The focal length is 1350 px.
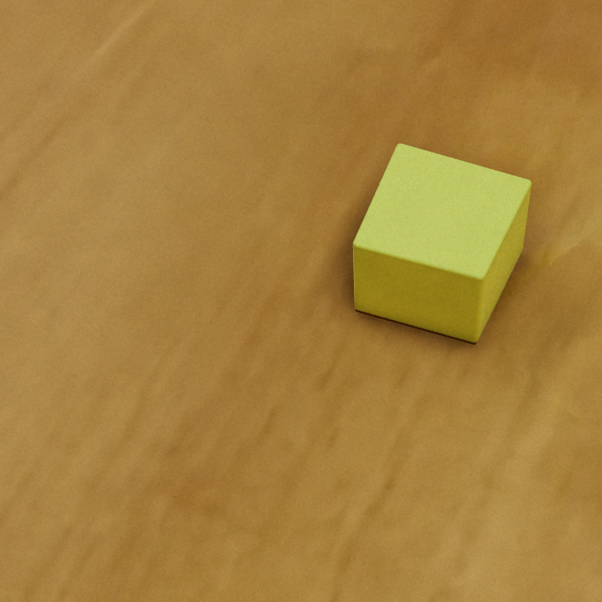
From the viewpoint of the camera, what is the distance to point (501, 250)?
0.305 m

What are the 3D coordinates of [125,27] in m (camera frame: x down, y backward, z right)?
(-0.078, -0.383, -0.050)

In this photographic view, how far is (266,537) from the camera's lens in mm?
299

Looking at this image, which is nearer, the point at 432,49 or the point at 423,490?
the point at 423,490

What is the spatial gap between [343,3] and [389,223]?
0.099 metres

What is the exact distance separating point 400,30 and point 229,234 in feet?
0.261

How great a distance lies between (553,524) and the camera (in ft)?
0.965

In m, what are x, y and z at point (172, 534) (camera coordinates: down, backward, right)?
(0.052, -0.301, -0.029)

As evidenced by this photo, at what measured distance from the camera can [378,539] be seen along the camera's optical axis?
296mm

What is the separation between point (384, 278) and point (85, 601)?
0.324 feet

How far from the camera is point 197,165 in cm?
35.5

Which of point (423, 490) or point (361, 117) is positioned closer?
point (423, 490)

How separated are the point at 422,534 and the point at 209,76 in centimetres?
14.5

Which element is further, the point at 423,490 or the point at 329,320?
the point at 329,320

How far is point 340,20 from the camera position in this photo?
0.377 meters

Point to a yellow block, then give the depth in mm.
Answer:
(412, 261), 302 mm

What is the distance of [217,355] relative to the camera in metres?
0.324

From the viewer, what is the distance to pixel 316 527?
29.9 cm
